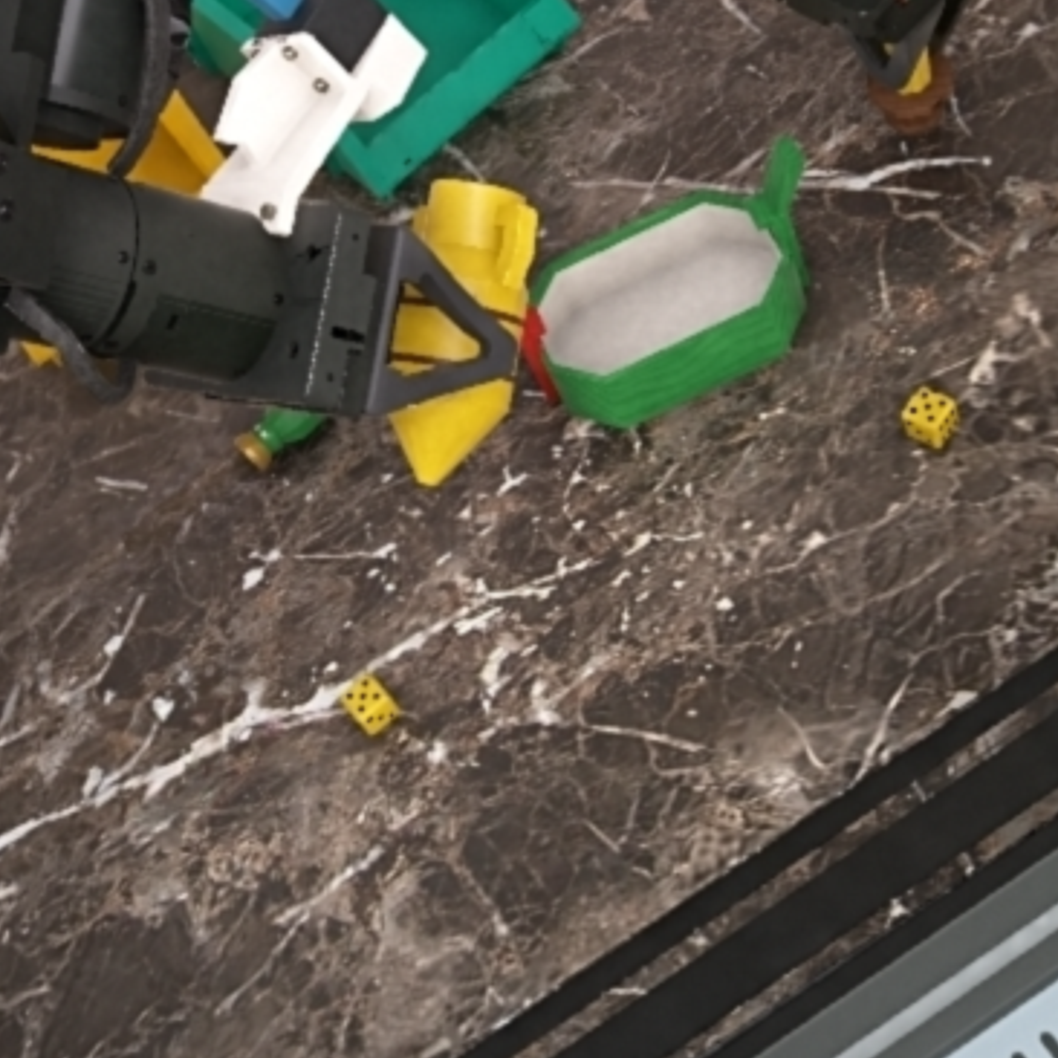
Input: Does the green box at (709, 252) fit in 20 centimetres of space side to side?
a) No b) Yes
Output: b
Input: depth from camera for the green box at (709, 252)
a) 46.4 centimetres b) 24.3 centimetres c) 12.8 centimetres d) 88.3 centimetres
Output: d
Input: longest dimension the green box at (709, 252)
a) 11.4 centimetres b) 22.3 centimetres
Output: a
